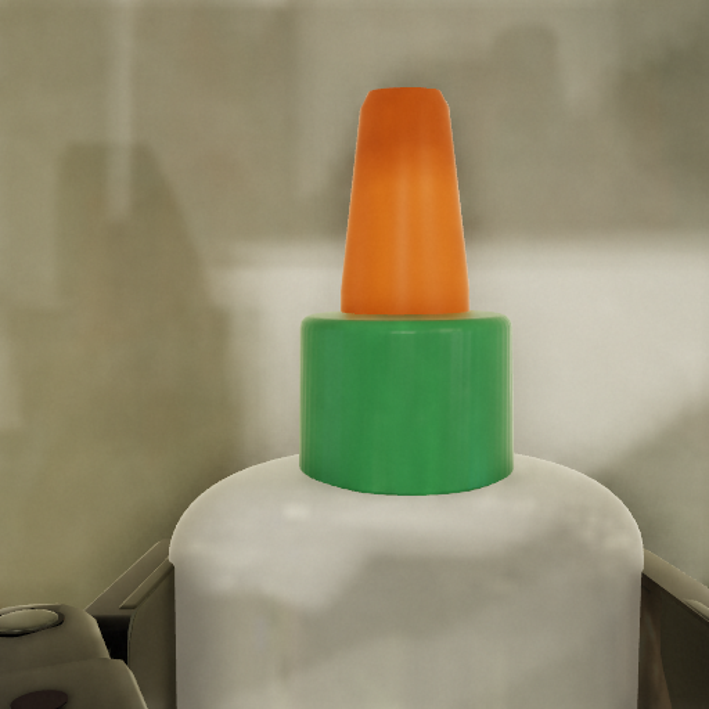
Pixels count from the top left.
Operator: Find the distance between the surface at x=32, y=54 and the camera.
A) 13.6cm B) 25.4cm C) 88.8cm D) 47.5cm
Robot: A
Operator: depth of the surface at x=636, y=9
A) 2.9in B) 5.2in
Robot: B
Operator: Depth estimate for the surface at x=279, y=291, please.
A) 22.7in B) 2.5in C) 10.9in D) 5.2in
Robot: D
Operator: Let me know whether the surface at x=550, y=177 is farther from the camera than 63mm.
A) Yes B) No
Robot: A
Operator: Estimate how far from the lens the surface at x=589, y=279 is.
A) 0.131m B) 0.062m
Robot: A
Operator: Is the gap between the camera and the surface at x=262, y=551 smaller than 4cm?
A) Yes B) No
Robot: B
